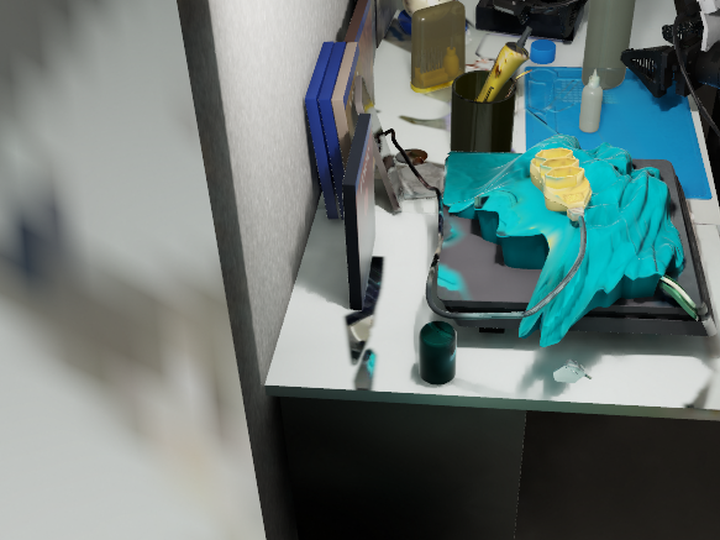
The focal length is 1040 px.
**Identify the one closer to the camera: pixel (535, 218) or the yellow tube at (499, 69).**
pixel (535, 218)

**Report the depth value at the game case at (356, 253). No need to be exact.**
around 109 cm

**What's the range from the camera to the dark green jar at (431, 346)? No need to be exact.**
around 102 cm

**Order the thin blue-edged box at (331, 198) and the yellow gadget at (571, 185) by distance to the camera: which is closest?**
the yellow gadget

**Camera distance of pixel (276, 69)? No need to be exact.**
around 104 cm

